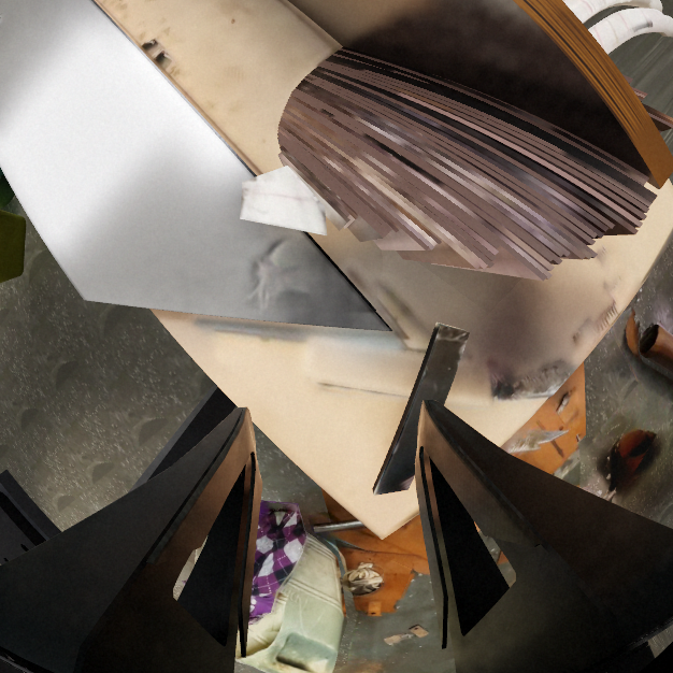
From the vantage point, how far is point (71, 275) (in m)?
0.143

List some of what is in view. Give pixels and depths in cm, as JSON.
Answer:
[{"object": "grey metal sheet", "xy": [173, 245], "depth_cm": 14.2}, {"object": "lime green tub", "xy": [3, 233], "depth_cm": 53.6}, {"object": "dark flat metal bar", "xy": [445, 352], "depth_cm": 15.7}]

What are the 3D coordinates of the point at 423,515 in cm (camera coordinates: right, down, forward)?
(2.2, 4.5, 9.0)

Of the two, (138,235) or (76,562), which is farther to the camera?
(138,235)

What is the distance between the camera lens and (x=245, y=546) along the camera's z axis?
0.080 metres

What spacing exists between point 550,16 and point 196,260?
14.2 cm

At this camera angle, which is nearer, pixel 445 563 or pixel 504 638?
pixel 504 638

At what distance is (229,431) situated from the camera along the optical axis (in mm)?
83

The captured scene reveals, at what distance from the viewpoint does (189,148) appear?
0.133m

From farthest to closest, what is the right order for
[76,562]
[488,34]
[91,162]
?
[91,162] → [488,34] → [76,562]

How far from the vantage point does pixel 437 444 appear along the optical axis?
0.268ft

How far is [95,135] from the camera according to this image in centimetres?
13.0

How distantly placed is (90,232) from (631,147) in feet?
0.624

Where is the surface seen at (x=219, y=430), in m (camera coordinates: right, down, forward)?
(-0.026, 0.022, 0.083)

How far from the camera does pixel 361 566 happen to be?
0.786m

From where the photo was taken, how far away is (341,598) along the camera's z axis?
580 millimetres

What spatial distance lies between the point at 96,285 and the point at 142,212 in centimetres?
3.9

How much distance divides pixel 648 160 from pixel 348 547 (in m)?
0.872
